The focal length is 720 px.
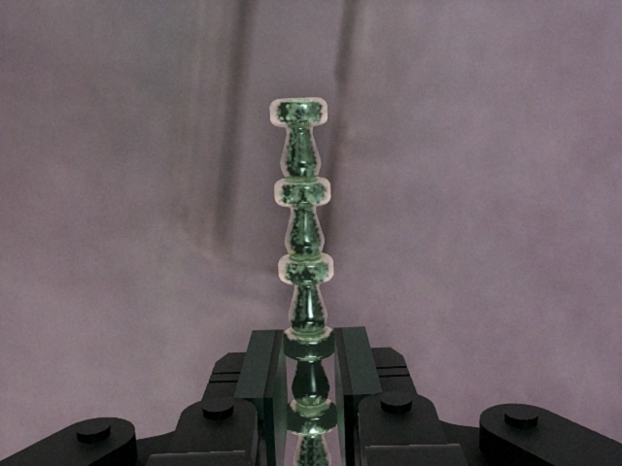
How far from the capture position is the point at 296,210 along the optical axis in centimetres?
14.7

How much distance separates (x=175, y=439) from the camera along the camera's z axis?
0.106 m

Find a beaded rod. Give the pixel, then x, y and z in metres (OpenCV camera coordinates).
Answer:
(300,414), at (-0.002, 0.038, 0.151)

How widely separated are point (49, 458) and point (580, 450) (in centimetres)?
7.4

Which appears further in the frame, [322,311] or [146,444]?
[322,311]

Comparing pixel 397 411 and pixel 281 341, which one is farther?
pixel 281 341

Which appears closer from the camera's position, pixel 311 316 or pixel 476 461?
pixel 476 461

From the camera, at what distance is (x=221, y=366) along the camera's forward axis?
14.5cm

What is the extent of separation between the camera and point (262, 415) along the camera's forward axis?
4.77 inches

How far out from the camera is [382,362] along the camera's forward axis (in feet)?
0.471

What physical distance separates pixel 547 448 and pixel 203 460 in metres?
0.047

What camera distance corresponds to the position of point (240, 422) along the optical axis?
110 millimetres

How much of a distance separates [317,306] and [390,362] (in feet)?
0.062

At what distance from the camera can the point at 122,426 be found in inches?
4.33

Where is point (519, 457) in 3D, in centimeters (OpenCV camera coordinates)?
(2.9, 3.1, 10.0)

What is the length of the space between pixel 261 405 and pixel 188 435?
0.69 inches

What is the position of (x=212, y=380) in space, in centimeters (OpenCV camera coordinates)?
(-1.9, 2.8, 13.8)

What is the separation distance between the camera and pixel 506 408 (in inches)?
4.26
